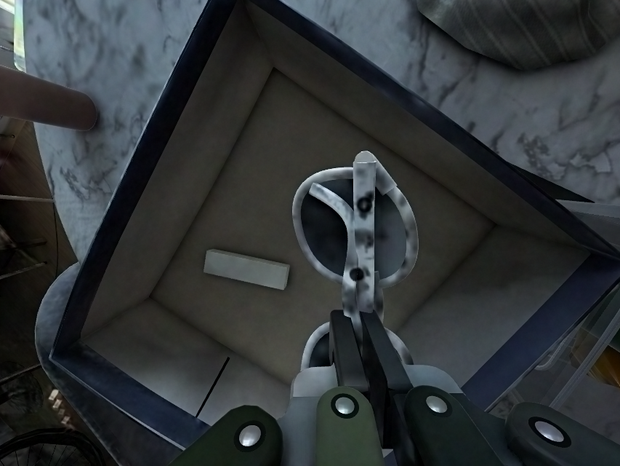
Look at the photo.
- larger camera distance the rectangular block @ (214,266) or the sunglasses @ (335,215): The rectangular block.
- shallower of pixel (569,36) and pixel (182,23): Pixel (569,36).
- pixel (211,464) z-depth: 41 millimeters.
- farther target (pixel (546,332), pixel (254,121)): Pixel (254,121).
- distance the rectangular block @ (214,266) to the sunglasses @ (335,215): 219 millimeters.
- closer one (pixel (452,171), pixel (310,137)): Pixel (452,171).
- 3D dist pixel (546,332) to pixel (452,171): 120 millimeters.
